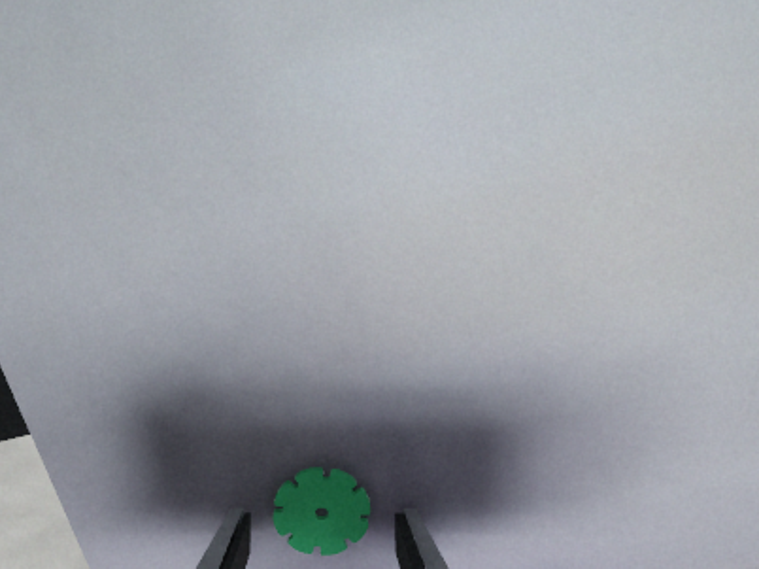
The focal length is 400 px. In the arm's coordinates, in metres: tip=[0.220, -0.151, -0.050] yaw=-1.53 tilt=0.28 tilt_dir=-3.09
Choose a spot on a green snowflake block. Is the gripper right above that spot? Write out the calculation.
Green snowflake block: pixel (350, 503)
Spot straight below the gripper: (323, 505)
Offset right in the image ~ 0.010 m
Offset up in the image ~ 0.003 m
Image right, in the arm's axes = (cos(yaw), sin(yaw)) = (cos(-1.53), sin(-1.53)) = (0.041, -0.999)
Image up, in the arm's axes = (-sin(yaw), cos(yaw)) = (0.999, 0.041)
Move = offset right * image right + offset up * image up = 0.010 * (0.041, -0.999) + 0.003 * (0.999, 0.041) = (0.003, -0.010) m
Goal = tip + move = (0.220, -0.151) + (0.003, -0.010) = (0.223, -0.161) m
Length of the move = sqrt(0.003**2 + (-0.010)**2) = 0.010 m
Lined up (within 0.02 m)? 0.010 < 0.02, so yes
